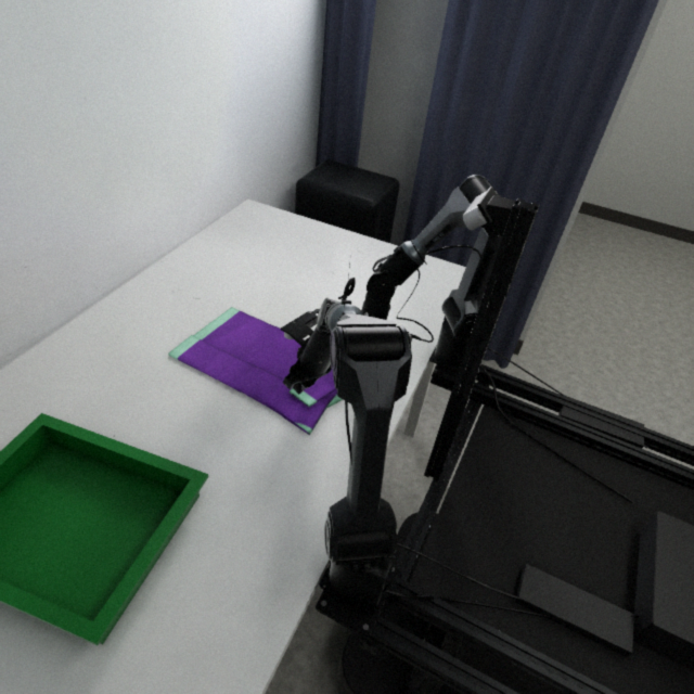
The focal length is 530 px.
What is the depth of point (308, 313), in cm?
106.3
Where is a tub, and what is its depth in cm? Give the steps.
Location: (68, 531)
Edges: (35, 617), (115, 440)
Apparent span = √((115 − 35)² + (617 − 440)²) = 194 px
Actual span ≈ 29.9 cm
Distance = focal length × actual span / apparent span = 530 × 29.9 / 194 = 81.7 cm
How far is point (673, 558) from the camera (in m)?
0.913
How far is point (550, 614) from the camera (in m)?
0.874
